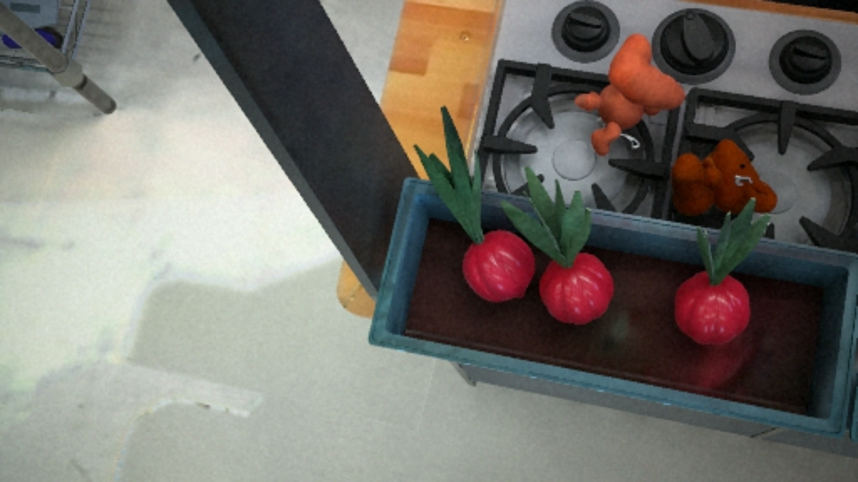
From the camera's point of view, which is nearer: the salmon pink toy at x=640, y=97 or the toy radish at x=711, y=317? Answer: the toy radish
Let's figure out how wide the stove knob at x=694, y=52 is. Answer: 48 millimeters
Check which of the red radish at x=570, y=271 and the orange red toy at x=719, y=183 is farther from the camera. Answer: the orange red toy
